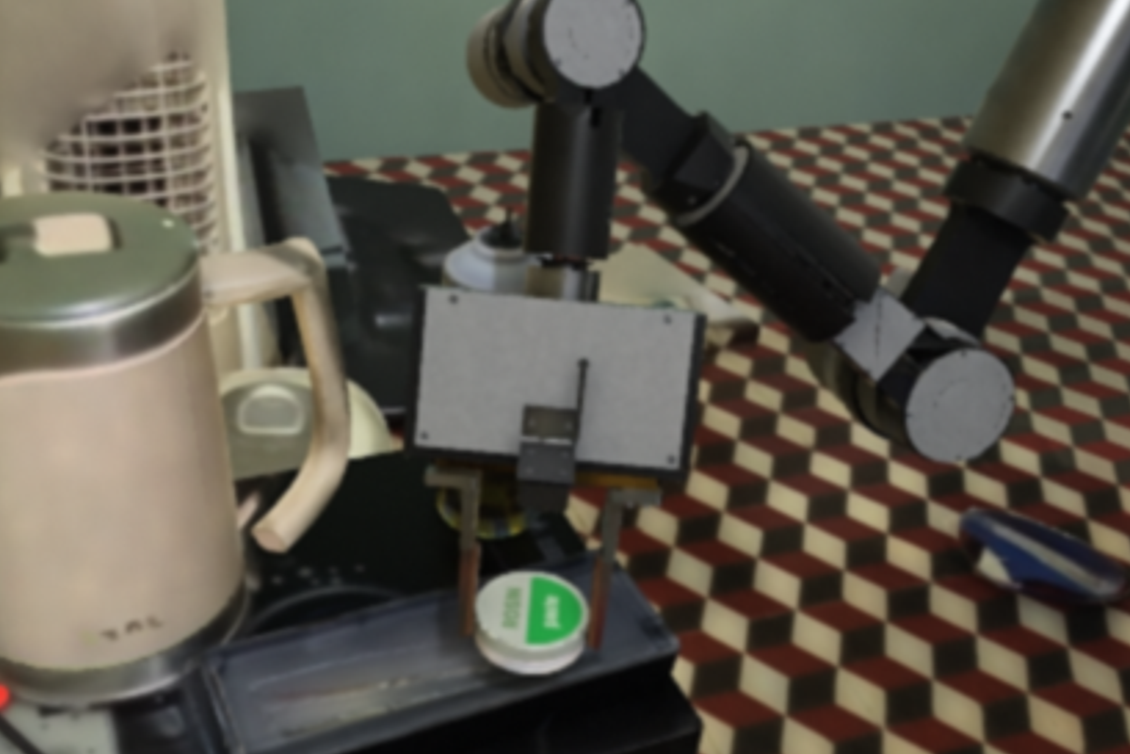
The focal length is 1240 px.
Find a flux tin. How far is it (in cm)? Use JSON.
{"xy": [545, 628], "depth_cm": 63.5}
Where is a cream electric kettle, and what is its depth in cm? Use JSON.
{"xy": [92, 462], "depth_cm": 59.2}
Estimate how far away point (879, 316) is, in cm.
72.5
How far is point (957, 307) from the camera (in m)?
0.801
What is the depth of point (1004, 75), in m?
0.767
